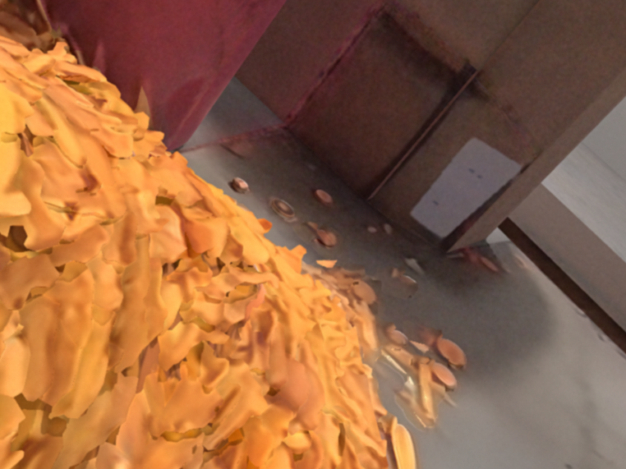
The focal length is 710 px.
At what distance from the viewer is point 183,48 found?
2.306 feet

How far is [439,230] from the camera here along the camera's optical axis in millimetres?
1123

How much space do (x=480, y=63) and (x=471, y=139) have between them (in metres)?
0.109

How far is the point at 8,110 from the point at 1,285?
77 mm

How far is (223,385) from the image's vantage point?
0.417m

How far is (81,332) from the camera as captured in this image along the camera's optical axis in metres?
0.317

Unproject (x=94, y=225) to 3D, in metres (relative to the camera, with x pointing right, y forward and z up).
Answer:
(-0.104, 0.338, 0.004)

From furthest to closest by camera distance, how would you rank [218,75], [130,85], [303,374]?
1. [218,75]
2. [130,85]
3. [303,374]

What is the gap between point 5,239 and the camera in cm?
31.2

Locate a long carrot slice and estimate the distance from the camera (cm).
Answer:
(405, 464), 68.0 cm

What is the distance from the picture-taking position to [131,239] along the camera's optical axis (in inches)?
13.60

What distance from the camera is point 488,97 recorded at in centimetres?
100.2

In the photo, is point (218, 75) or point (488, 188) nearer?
point (218, 75)

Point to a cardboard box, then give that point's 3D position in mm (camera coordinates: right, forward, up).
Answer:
(533, 93), at (310, 999, 199)

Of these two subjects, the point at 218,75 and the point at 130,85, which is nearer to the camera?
the point at 130,85

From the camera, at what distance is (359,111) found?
107.7 cm

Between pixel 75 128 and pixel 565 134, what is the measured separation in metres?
0.866

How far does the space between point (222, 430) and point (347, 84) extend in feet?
2.490

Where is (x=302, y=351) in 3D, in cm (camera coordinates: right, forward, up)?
(-0.7, 49.7, -8.2)
